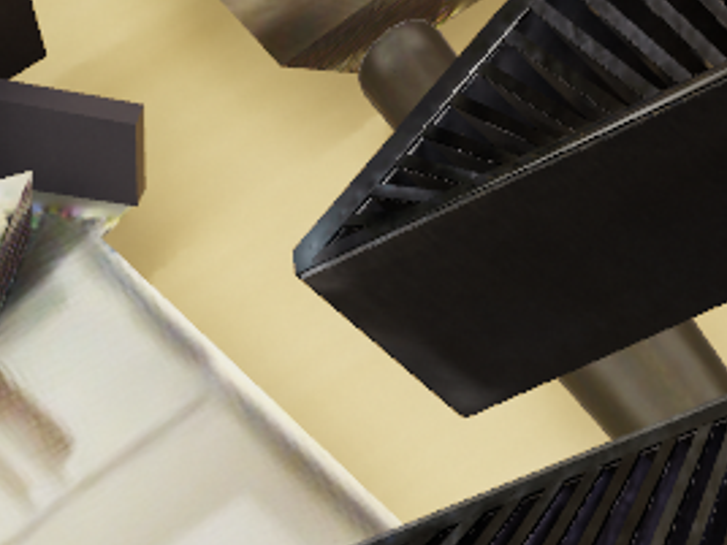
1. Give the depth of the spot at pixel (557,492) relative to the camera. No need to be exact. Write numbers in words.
Thirty-three centimetres.
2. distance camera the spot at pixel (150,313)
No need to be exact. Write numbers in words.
Forty-eight centimetres.
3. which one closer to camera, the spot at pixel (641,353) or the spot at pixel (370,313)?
The spot at pixel (370,313).
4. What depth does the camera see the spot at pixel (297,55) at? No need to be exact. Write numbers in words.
Fifty centimetres.
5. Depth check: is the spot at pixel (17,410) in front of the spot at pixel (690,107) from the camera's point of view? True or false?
False.
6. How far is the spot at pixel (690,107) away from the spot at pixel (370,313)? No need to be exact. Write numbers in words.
Four centimetres.
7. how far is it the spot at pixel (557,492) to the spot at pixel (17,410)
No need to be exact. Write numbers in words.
Fifteen centimetres.
